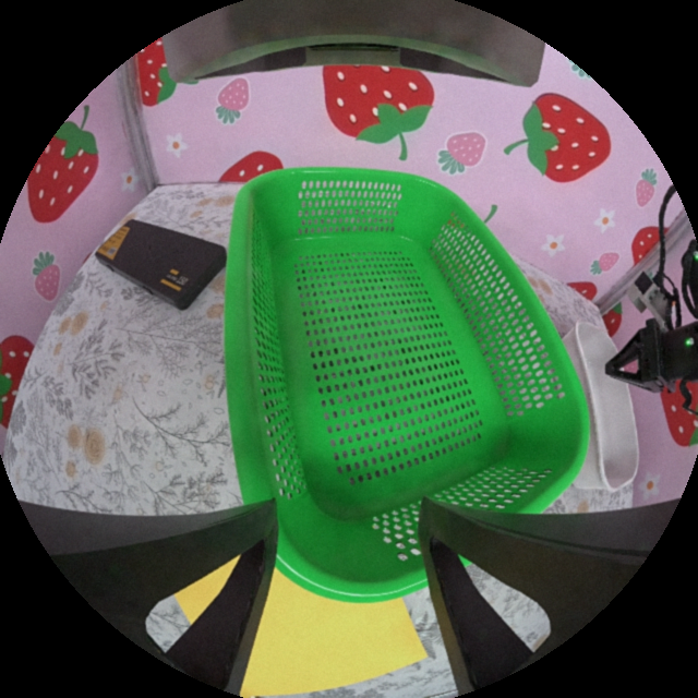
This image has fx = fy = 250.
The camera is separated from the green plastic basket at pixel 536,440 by 17.9 centimeters.
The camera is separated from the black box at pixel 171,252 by 24.5 centimeters.
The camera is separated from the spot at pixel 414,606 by 13.7 centimeters.
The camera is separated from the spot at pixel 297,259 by 28.8 centimeters.
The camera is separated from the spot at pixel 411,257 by 32.2 centimeters.
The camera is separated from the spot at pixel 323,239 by 30.6 centimeters.
